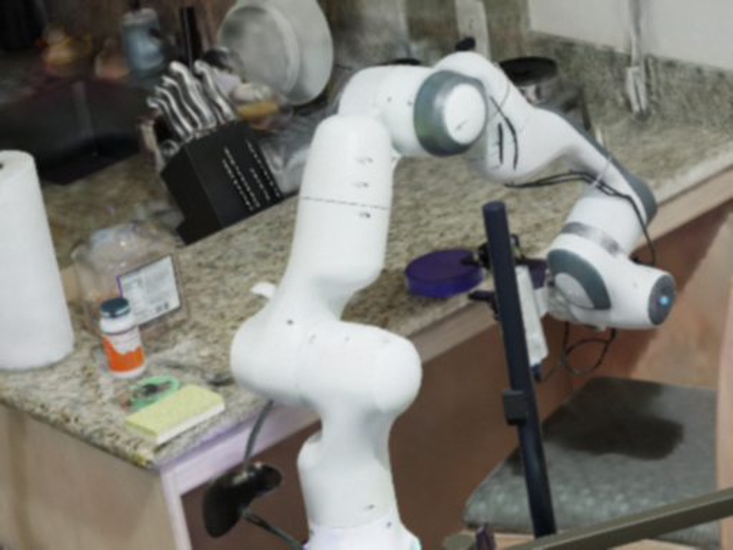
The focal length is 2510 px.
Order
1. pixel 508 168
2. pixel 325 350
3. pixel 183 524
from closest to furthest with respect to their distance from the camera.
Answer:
pixel 325 350 < pixel 508 168 < pixel 183 524

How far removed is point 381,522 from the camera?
3.033 m

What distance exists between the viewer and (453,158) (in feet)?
13.204

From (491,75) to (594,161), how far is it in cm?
24.2

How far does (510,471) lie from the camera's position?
3.742 meters

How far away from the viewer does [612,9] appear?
4053mm

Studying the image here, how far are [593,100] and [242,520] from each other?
89.9 centimetres

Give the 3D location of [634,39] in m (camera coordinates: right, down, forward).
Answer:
(0.427, -0.375, 3.991)

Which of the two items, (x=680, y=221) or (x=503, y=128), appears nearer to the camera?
(x=503, y=128)

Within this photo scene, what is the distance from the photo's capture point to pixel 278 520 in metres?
4.070

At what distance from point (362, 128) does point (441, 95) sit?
0.101 metres

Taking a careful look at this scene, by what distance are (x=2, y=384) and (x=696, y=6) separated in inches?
48.79

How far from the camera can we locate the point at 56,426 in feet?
11.170

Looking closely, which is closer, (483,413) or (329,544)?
(329,544)

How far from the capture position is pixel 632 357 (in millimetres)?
4318

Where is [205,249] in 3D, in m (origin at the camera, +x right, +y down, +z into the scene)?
(-0.247, -0.038, 3.836)

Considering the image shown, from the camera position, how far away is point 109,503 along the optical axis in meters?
3.438
